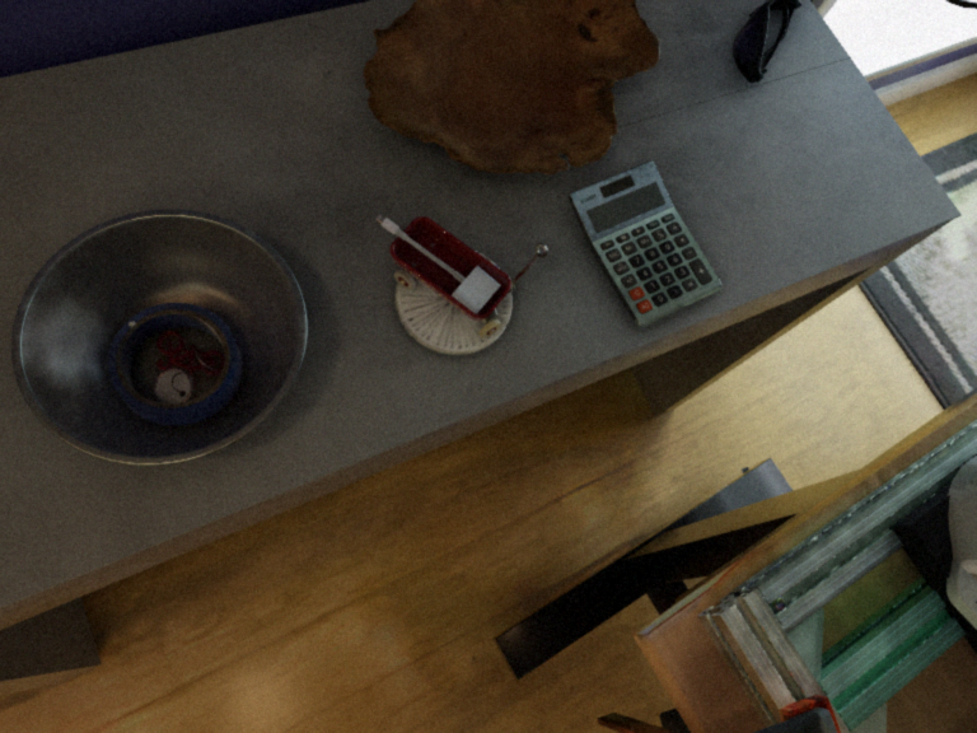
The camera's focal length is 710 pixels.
more remote of the steel bowl seen at (x=71, y=304) and the silver calculator:
the silver calculator
the silver calculator length:
14.2 cm
distance camera to the wooden tray seen at (x=510, y=84):
71.8 cm
lens-to-keychain distance:
57.1 cm
